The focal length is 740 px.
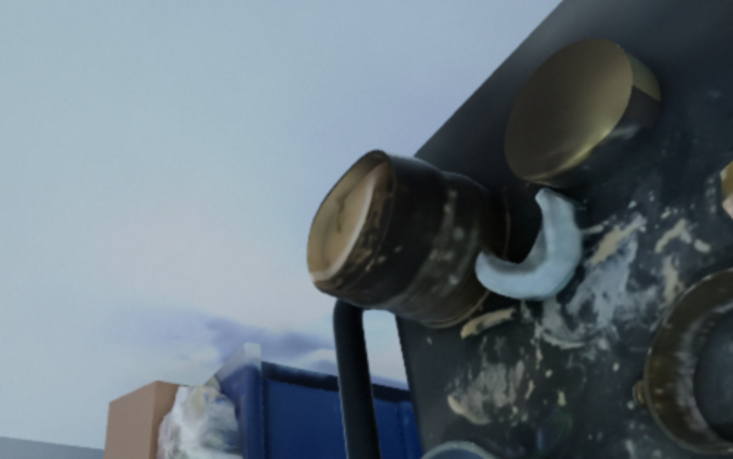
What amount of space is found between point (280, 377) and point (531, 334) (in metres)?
0.514

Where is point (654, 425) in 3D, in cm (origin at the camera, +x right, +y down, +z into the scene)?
(15.9, 10.9, 42.5)

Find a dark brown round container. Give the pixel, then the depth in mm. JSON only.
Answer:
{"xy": [406, 233], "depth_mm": 520}

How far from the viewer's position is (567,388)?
18.92 inches

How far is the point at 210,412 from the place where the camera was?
870 millimetres

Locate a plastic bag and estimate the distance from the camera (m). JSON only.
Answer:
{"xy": [189, 456], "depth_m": 0.832}

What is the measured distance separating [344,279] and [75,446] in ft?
3.183

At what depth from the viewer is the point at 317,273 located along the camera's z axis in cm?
59.4

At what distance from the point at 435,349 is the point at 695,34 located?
0.288 meters

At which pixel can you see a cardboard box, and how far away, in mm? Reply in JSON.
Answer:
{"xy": [134, 442], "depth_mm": 969}

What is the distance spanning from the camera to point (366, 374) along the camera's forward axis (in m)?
0.609

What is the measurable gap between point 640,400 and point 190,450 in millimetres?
571

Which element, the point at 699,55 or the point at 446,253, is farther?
the point at 446,253

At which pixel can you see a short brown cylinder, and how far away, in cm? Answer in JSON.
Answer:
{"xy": [611, 107], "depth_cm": 47.2}

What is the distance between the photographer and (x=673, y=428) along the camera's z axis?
0.386 metres

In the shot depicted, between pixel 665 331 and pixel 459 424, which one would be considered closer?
pixel 665 331

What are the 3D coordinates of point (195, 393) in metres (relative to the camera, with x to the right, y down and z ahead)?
(-0.215, 0.205, 0.906)

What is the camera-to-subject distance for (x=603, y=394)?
457 mm

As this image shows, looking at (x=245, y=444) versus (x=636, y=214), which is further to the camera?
(x=245, y=444)

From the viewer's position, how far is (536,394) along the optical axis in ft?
1.641

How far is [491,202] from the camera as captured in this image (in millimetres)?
571
